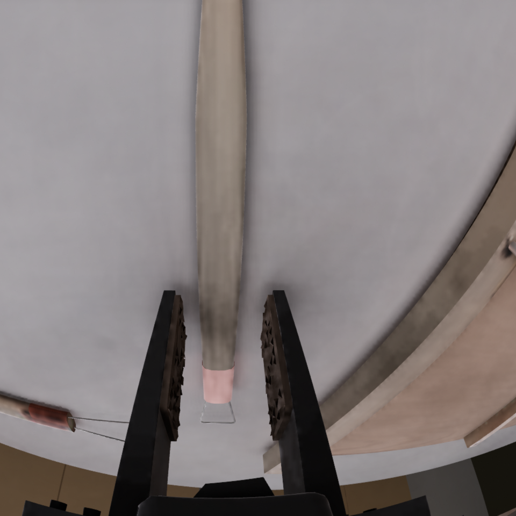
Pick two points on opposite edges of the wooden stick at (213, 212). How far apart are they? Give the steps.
Physical size ≈ 1.4 cm
Edge pixels: (196, 212), (243, 212)
Size in pixels = 243 - 196 = 47 px
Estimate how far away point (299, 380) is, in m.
0.08
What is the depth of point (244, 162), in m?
0.08
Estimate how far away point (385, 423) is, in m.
0.20
